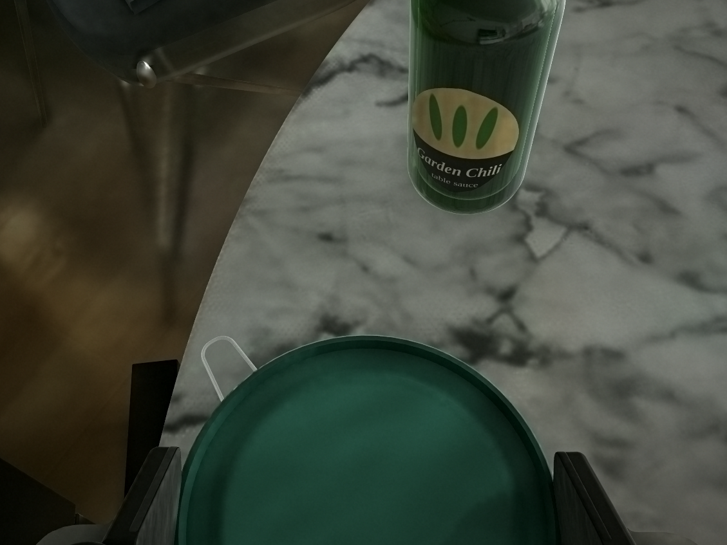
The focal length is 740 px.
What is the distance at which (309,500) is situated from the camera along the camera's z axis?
170 millimetres

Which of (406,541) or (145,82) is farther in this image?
(145,82)

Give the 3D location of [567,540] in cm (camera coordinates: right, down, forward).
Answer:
(4.3, 5.7, 15.8)

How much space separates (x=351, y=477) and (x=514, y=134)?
135 mm

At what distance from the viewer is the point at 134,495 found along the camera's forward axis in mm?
146

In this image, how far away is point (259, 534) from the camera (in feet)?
0.546

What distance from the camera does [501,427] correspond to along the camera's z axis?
0.587ft

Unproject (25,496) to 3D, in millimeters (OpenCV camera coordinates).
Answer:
(-224, 148, 488)

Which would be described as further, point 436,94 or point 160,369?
point 160,369

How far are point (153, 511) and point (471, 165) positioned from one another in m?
0.165

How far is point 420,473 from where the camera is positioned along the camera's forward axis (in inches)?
6.79

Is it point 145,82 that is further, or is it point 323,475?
point 145,82

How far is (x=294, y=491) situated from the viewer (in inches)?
6.72

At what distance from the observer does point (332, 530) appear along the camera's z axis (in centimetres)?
16.7

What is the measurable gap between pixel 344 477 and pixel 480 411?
0.037m

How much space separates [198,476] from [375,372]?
49 mm

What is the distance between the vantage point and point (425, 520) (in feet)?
0.550
